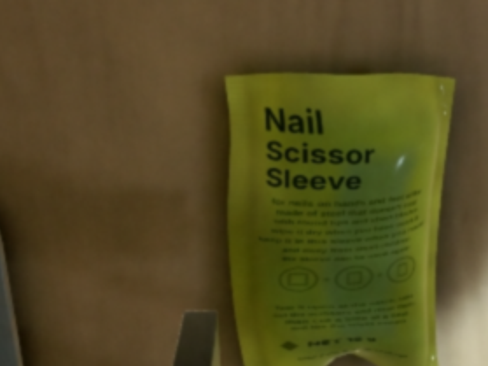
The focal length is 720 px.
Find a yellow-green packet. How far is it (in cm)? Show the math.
Pixel: (336, 191)
Endpoints: (340, 75), (340, 355)
Size in the image = 355 − 75 = 280 px
Real size ≈ 8.6 cm
Distance = focal length × real size ÷ size in the image = 720 × 8.6 ÷ 280 = 22.1 cm
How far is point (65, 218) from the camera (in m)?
0.23
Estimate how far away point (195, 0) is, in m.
0.21
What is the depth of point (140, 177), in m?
0.22
